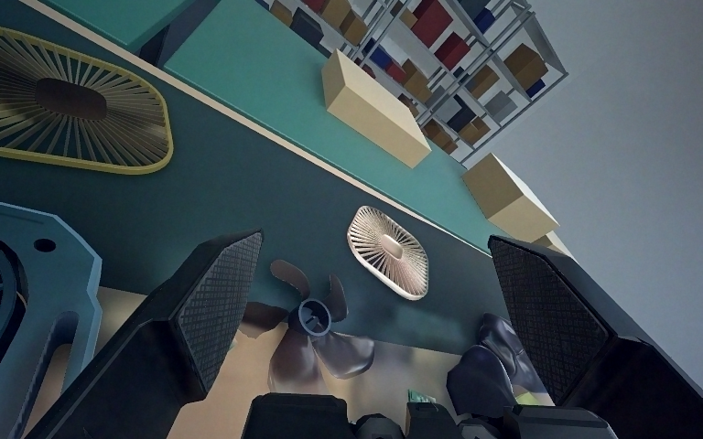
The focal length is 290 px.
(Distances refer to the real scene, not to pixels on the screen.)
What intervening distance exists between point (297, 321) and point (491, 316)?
0.404 metres

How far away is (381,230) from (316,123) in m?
0.273

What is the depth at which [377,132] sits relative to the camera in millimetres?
725

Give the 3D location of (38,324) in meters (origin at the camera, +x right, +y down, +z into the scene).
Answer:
(-0.140, 0.047, 0.130)

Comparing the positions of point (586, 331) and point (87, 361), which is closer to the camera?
point (586, 331)

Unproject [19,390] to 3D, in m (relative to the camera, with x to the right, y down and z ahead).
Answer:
(-0.133, 0.068, 0.116)

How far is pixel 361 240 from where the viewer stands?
42.1 centimetres

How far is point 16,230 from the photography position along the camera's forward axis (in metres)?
0.145

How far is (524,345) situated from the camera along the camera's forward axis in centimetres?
8.4

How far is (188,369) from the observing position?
6.4 cm

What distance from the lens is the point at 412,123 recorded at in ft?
2.774

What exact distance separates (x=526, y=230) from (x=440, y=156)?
0.432 metres

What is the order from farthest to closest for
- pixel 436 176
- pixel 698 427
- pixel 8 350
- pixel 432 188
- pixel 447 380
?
pixel 436 176, pixel 432 188, pixel 447 380, pixel 8 350, pixel 698 427

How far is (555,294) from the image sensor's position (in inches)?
2.81

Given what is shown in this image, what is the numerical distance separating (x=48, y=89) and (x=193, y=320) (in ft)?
1.050

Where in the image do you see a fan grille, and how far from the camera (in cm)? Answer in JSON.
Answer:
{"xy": [92, 103], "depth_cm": 26.7}

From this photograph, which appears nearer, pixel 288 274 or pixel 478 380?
pixel 288 274

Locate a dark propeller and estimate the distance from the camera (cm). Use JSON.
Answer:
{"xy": [287, 369], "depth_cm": 23.5}

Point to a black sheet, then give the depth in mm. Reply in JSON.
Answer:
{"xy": [467, 390], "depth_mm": 357}

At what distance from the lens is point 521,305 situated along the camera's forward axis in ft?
0.281
